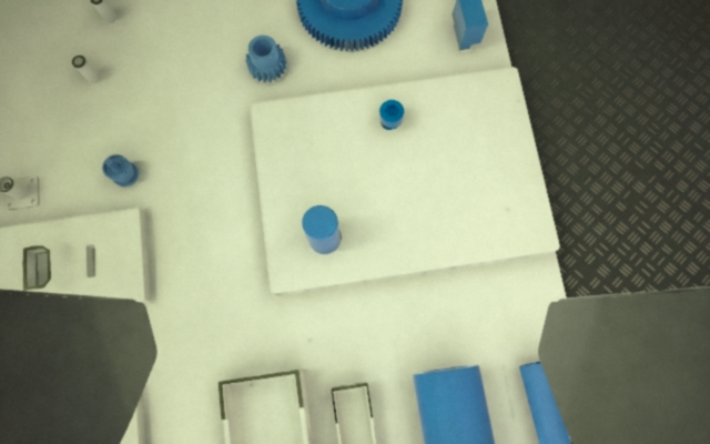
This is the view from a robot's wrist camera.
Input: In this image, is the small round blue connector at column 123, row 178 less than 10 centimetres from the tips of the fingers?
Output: No.
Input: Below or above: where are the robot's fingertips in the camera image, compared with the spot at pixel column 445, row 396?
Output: In the camera image, the robot's fingertips are above the spot at pixel column 445, row 396.
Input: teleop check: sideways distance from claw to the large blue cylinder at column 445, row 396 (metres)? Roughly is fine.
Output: 0.04 metres to the right.
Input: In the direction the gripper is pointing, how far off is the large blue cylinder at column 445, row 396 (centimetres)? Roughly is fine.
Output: 10 centimetres in the pointing direction.
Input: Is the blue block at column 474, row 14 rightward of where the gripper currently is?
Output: Yes.
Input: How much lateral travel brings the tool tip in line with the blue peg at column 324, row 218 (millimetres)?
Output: For the blue peg at column 324, row 218: 13 millimetres to the left.
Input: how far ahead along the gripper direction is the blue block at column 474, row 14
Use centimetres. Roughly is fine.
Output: 25 centimetres in the pointing direction.
